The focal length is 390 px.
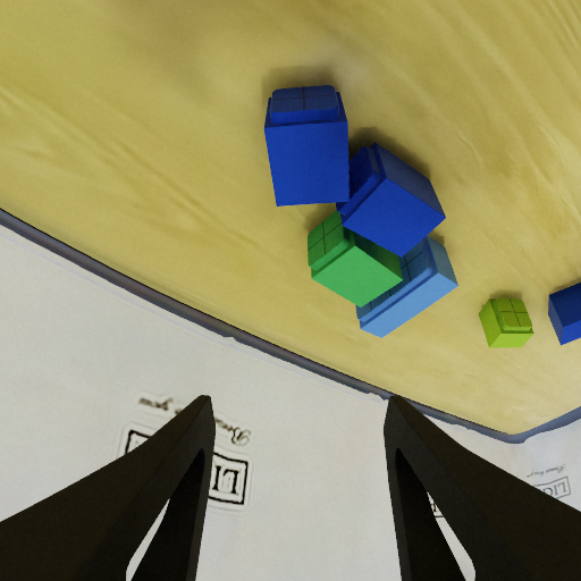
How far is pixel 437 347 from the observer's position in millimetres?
318

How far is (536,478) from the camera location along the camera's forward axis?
48.6 cm

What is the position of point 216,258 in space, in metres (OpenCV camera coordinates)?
(-0.046, -0.020, 0.237)

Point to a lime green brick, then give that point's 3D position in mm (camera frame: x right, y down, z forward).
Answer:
(499,316), at (151, 20, 253)

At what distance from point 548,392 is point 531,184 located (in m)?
0.360

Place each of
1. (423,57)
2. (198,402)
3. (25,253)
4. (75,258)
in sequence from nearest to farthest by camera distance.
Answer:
1. (198,402)
2. (423,57)
3. (25,253)
4. (75,258)

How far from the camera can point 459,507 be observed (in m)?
0.054

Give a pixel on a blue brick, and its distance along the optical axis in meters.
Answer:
[295,140], 0.141 meters

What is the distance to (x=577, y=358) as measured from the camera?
350 mm

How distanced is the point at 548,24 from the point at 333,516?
342 millimetres

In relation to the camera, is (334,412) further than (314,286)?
Yes

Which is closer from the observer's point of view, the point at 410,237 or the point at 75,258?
the point at 410,237

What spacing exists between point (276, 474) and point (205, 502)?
0.622 ft

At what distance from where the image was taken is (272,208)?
0.678ft

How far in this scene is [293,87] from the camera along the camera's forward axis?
0.151 meters

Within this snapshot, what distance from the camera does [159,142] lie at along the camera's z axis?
17.4 centimetres

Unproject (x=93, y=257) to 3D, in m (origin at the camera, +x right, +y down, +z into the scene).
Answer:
(-0.132, -0.021, 0.237)

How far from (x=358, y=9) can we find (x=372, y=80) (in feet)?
0.108

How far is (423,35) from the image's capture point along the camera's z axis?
0.432ft
